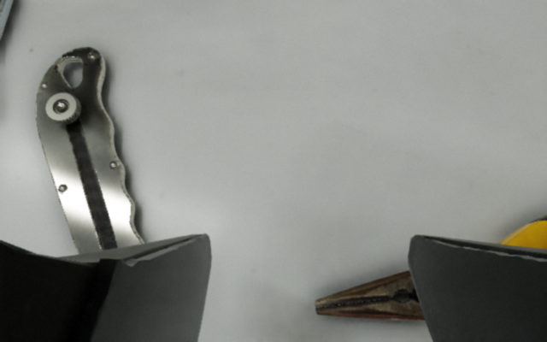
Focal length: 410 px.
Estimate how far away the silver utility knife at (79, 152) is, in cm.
17.8
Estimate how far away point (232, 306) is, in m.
0.18
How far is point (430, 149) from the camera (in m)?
0.20
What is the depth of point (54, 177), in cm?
18.2
